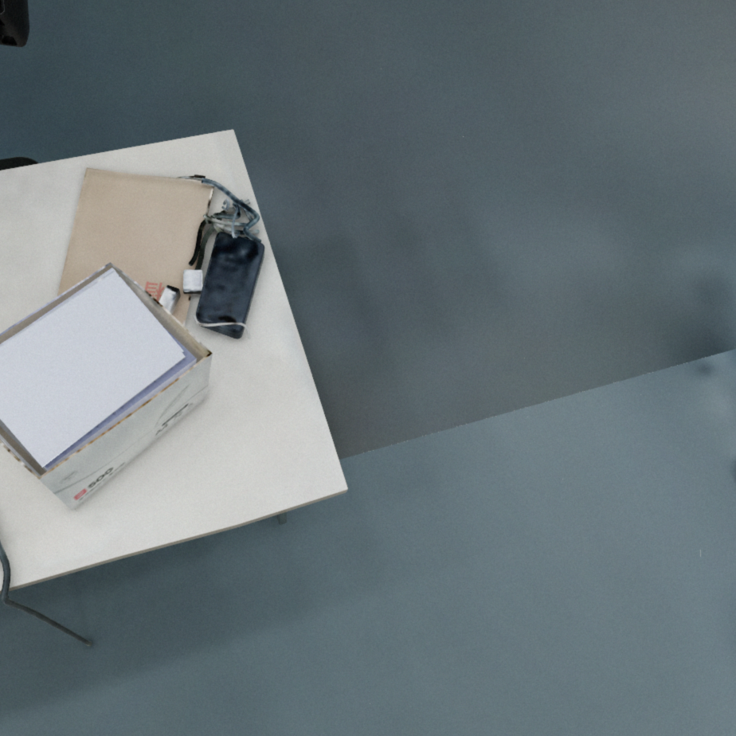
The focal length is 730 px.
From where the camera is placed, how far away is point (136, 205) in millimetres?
1550

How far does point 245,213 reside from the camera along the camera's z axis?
159.0 centimetres

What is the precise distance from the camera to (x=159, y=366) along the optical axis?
1.22m

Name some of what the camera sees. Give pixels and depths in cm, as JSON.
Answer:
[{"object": "black cable", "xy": [5, 589], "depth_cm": 121.1}, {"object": "dark rectangular box", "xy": [240, 279], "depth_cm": 149.2}]

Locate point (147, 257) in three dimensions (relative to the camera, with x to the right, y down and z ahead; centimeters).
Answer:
(-46.3, -23.0, 151.1)

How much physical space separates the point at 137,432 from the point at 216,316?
308mm

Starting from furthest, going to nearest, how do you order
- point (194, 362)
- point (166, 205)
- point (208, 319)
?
point (166, 205) > point (208, 319) > point (194, 362)

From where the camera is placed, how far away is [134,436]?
1255 mm

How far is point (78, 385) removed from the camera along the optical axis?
3.843ft

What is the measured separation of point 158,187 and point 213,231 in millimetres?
158

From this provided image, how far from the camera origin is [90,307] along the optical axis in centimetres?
121.2

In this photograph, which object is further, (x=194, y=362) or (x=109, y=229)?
(x=109, y=229)

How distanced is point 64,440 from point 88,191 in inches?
25.43

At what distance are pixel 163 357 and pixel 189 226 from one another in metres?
0.43

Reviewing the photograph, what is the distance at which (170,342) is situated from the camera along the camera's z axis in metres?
1.23

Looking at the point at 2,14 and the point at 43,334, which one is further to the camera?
the point at 2,14

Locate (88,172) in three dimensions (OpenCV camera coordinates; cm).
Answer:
(-60.6, -42.1, 156.0)

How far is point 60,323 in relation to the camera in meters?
1.19
